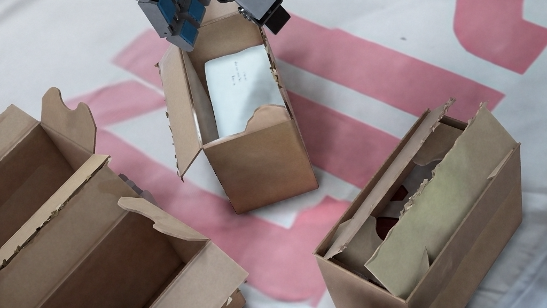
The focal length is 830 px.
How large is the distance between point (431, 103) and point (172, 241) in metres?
0.383

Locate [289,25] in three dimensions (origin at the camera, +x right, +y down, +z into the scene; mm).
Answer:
(24, -194, 1244)

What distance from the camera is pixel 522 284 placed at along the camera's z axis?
2.944ft

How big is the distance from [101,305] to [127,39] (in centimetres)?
52.2

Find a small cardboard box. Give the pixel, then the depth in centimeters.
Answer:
(429, 238), 78.4 centimeters

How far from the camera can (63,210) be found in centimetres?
89.2

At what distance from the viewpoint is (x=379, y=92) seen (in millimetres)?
1117

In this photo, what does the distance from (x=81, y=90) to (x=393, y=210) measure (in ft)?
1.949

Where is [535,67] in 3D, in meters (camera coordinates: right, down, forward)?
(0.342, -0.113, 1.078)

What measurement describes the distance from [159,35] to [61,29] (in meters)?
0.518

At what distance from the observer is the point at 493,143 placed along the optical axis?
82.6 cm

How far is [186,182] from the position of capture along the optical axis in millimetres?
1105

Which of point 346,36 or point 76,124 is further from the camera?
point 346,36

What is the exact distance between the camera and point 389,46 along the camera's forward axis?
1165mm

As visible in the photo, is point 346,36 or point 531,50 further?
point 346,36

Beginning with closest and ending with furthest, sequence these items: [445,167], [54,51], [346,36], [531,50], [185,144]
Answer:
[445,167] < [185,144] < [531,50] < [346,36] < [54,51]

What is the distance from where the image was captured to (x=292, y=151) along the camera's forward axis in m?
0.980

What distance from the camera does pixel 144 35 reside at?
131.6cm
